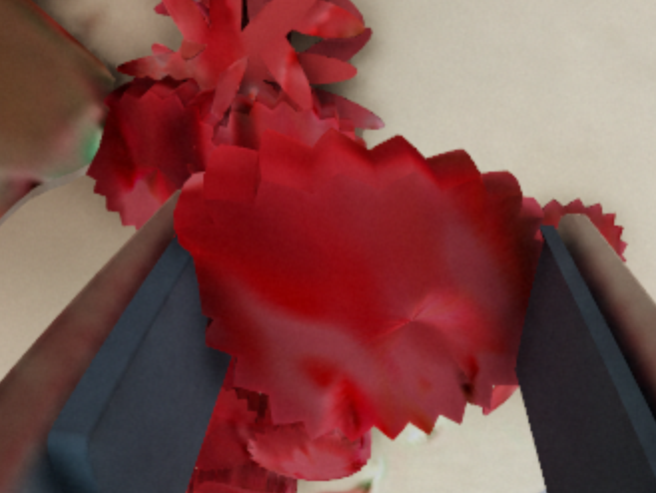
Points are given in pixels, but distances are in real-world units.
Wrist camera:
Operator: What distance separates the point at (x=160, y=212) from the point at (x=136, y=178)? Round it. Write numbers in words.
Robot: Twelve centimetres
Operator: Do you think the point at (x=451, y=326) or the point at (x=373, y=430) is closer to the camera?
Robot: The point at (x=451, y=326)
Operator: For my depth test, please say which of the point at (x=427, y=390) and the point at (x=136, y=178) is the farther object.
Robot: The point at (x=136, y=178)
